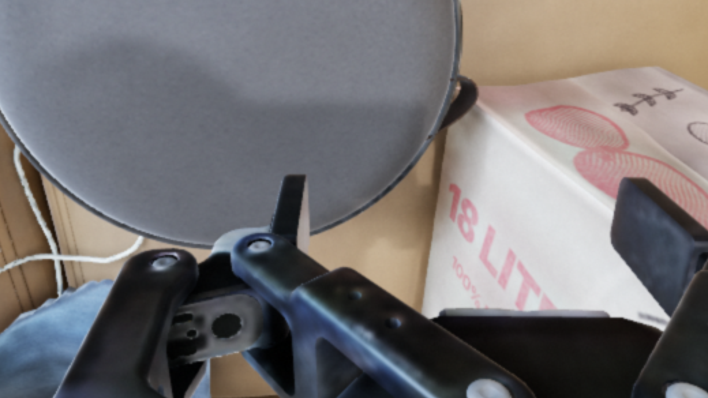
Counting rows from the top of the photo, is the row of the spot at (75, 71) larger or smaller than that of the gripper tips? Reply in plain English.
The row number is smaller for the spot at (75, 71).
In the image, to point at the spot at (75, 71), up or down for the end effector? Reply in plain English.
It has to go up to point at the spot at (75, 71).
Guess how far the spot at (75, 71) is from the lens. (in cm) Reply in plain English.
The spot at (75, 71) sits about 24.3 cm away.
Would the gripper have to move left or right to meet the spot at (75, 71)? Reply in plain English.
Hmm, left.
